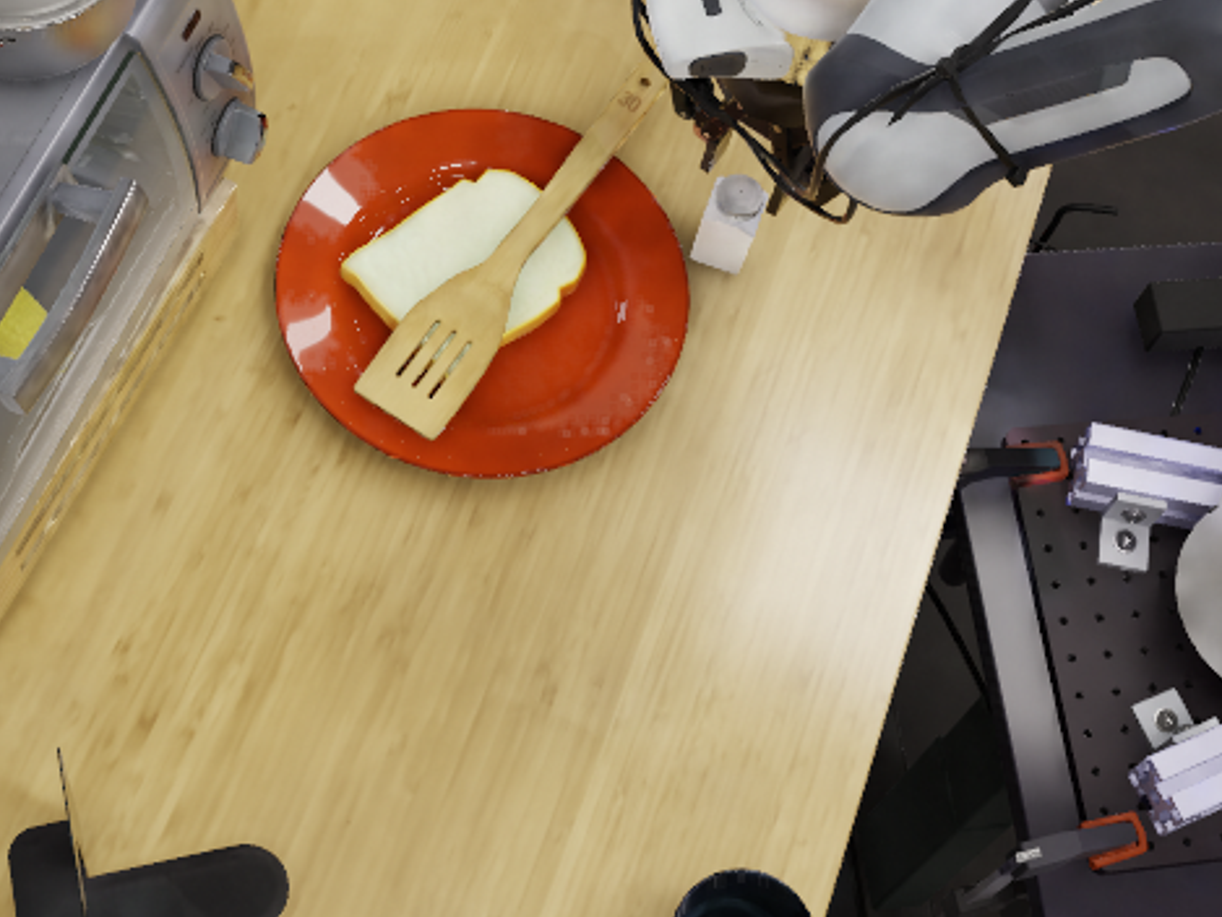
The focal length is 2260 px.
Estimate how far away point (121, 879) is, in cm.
124.1
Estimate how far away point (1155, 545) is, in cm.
152.7
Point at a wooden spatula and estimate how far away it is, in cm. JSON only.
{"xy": [470, 295], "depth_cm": 139.9}
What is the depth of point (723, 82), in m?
1.284
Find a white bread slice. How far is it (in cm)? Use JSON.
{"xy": [441, 225], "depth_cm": 142.1}
